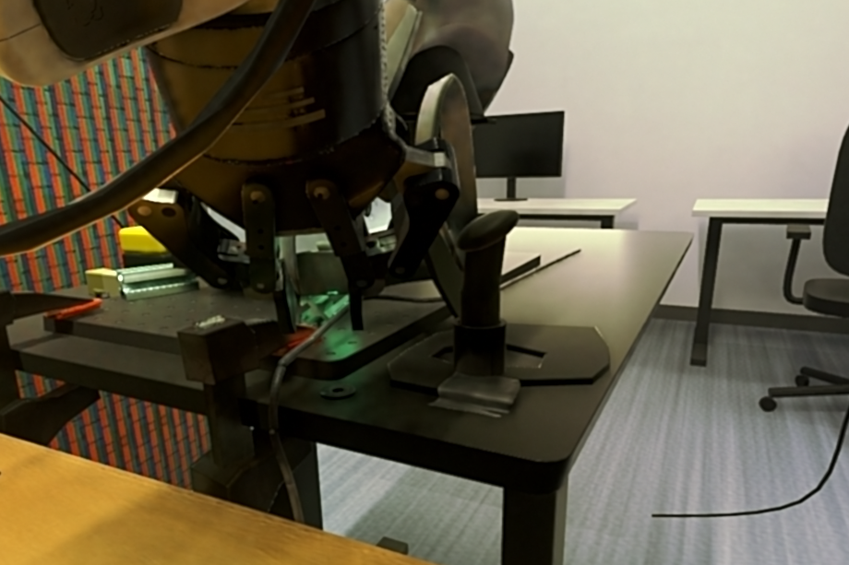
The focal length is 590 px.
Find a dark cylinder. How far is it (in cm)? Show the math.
Pixel: (464, 237)
Opposite edges: (442, 78), (500, 312)
Apparent size = √((500 − 442)² + (312 − 78)²) = 241 px
Real size ≈ 13.1 cm
Distance from the camera = focal length × real size ÷ apparent size = 590 × 13.1 ÷ 241 = 32.1 cm
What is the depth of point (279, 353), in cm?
37.3
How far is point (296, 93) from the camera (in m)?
0.17
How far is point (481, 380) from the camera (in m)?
0.34
